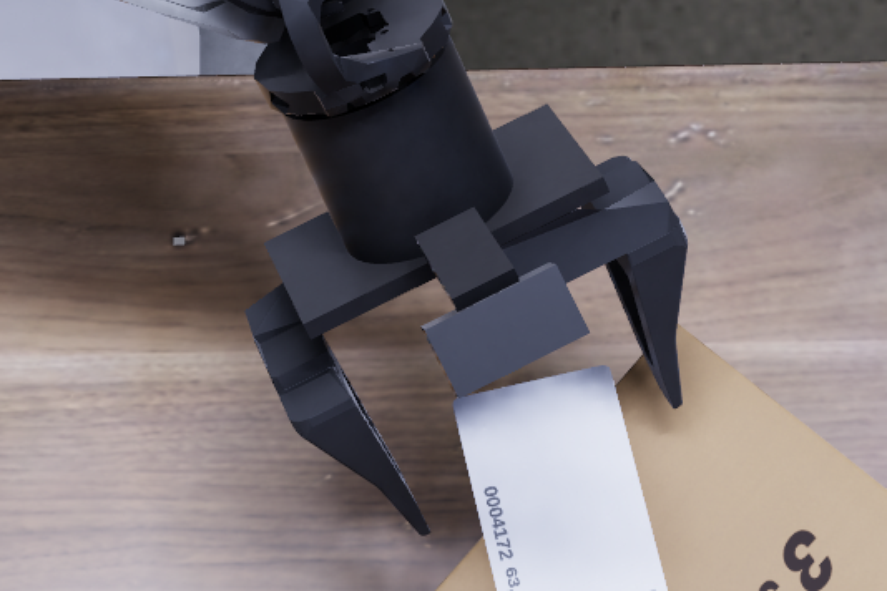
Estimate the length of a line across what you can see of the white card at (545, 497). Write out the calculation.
Real size ≈ 5.4 cm
Opposite edges: (478, 514), (637, 476)
Apparent size = √((637 - 478)² + (514 - 476)²) = 163 px
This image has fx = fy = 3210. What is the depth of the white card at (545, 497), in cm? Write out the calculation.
Depth = focal length · real size / apparent size = 3210 · 5.4 / 163 = 106.3 cm
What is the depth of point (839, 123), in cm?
119.4
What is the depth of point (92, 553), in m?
1.152
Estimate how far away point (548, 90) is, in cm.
120.3
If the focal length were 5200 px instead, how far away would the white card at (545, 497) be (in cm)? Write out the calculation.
Depth = focal length · real size / apparent size = 5200 · 5.4 / 163 = 172.3 cm
